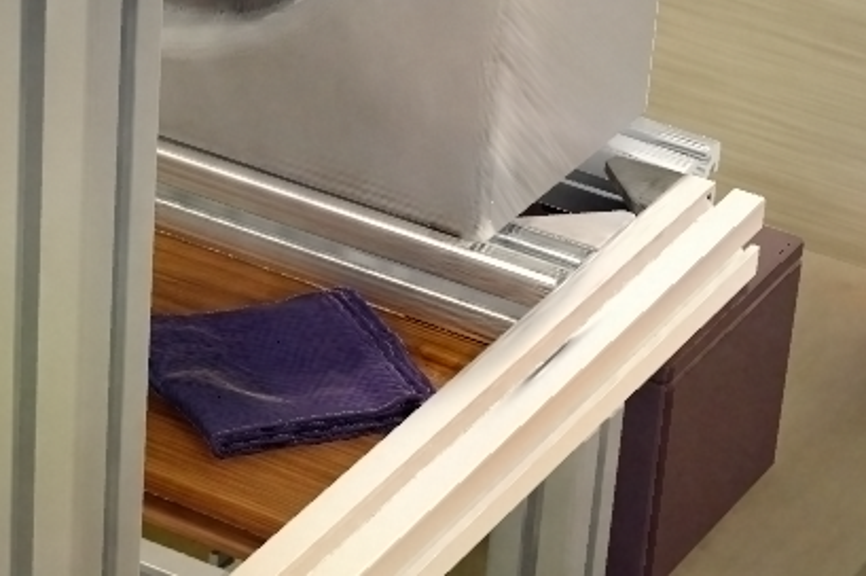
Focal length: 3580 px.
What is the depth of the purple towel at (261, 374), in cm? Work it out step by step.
Actual size ≈ 11.0 cm
Endpoints: (154, 391), (408, 353)
Apparent size = sqrt((408 - 154)^2 + (391 - 353)^2) = 257 px
Distance = focal length * actual size / apparent size = 3580 * 11.0 / 257 = 153.2 cm
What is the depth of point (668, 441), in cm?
153.0
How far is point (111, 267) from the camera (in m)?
1.048
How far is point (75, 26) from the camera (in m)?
1.000
